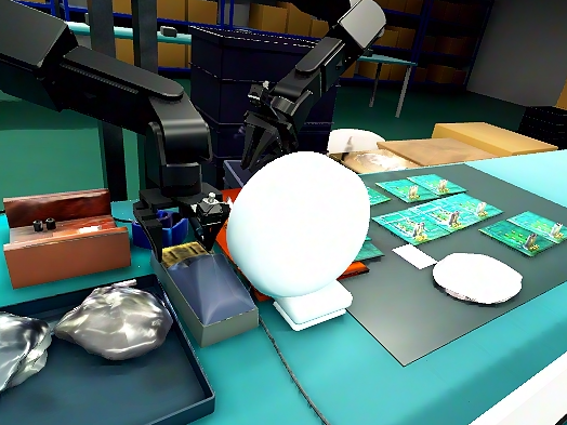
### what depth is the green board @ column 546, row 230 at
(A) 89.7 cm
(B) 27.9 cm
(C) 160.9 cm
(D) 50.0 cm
A

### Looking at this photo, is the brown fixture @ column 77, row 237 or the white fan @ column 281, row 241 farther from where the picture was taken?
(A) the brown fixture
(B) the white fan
A

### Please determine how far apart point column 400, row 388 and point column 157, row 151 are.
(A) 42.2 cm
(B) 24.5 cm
A

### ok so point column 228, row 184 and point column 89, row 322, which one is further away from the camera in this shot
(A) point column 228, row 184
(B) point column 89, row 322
A

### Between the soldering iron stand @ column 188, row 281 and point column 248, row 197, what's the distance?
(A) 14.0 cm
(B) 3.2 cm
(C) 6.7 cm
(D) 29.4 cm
A

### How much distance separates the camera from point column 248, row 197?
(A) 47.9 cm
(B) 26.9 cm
A

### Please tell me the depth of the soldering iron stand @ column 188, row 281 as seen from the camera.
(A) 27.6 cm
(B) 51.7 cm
B

